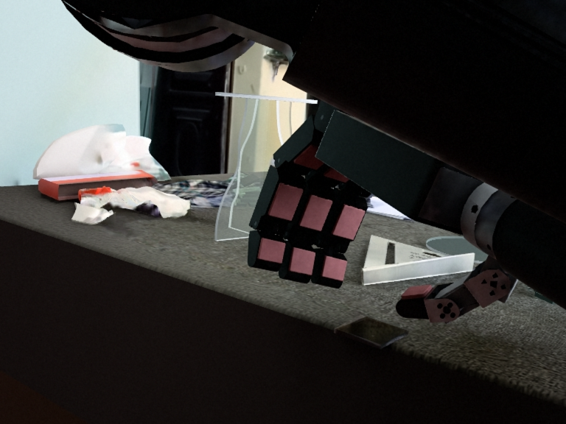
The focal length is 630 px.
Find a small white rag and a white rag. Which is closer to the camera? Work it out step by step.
Small white rag: pixel (103, 216), depth ≈ 92.8 cm
White rag: pixel (131, 200), depth ≈ 105.7 cm
Depths: 92.8 < 105.7
Closer: small white rag
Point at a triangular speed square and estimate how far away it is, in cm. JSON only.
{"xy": [413, 269], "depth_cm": 76.8}
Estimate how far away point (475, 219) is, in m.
0.361
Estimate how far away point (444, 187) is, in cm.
36.0
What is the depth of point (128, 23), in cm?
20.8
